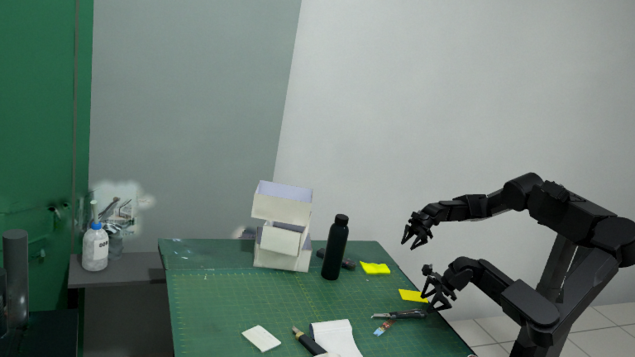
Operator: Determine the additional camera distance of the translucent glue bottle near (100, 242) over the point at (249, 353). [m] Just the number.
Robot: 0.52
Operator: Determine the additional camera distance of the black bottle near (331, 254) over the white rectangular slab near (251, 335). [m] Just the number.
Robot: 0.34
Operator: How far does the black bottle near (331, 254) sit from the translucent glue bottle near (100, 242) in m? Just the number.
Robot: 0.89
